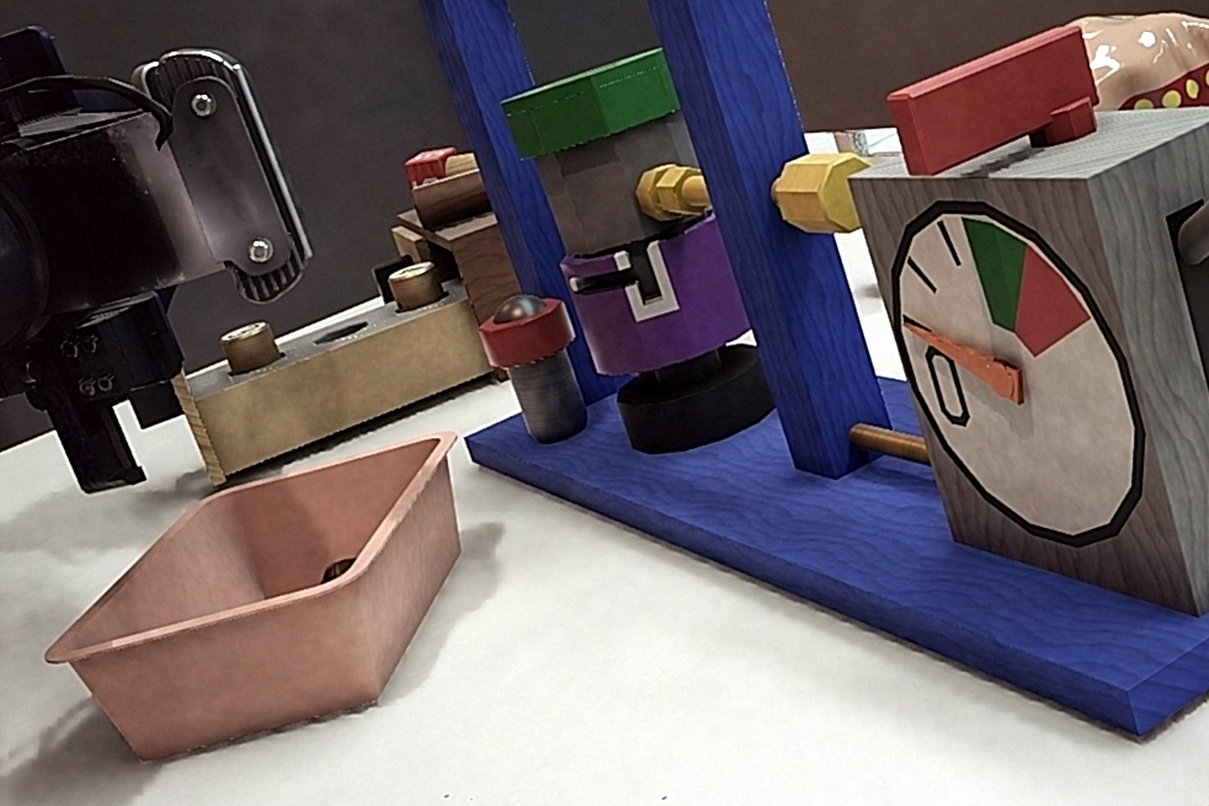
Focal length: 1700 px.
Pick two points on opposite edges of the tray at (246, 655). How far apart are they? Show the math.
True span: about 14.9 cm
Edges: (50, 663), (461, 551)
Span in pixels = sqrt((461 - 50)^2 + (663 - 551)^2) = 426 px
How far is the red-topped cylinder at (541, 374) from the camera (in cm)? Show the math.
True span: about 6.1 cm
Edges: (513, 296), (565, 439)
Span in pixels = sqrt((565 - 513)^2 + (439 - 296)^2) = 152 px
Distance from the camera = focal length * true span / span in pixels = 1700 * 6.1 / 152 = 68.2 cm
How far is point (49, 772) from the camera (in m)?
0.549
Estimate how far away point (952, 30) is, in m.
1.027
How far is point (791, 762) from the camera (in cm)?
41.5
